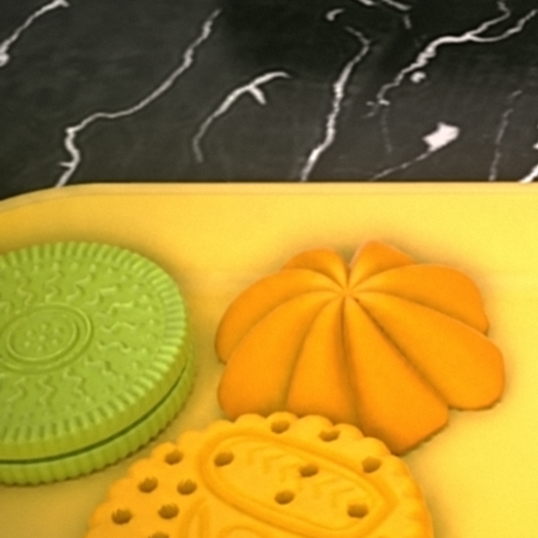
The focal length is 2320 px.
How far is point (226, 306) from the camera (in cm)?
37.5
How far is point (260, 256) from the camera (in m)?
0.377
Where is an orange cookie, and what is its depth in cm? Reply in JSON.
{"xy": [305, 352], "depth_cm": 34.6}
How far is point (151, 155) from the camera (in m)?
0.413
